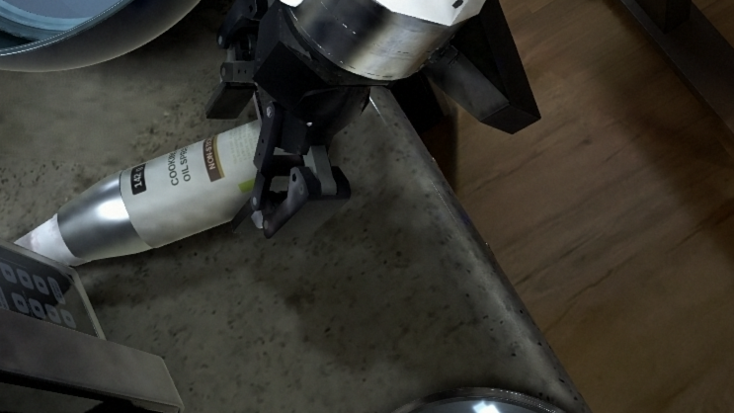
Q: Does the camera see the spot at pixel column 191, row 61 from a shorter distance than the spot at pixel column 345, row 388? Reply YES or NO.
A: NO.
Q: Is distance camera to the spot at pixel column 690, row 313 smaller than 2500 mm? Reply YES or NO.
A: YES.
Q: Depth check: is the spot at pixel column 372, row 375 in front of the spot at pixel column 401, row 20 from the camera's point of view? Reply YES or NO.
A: NO.
